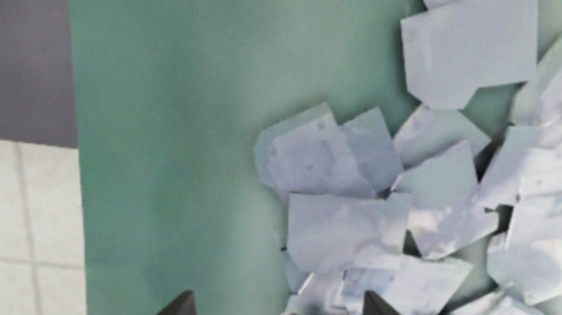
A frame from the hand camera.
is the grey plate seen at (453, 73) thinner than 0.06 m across yes
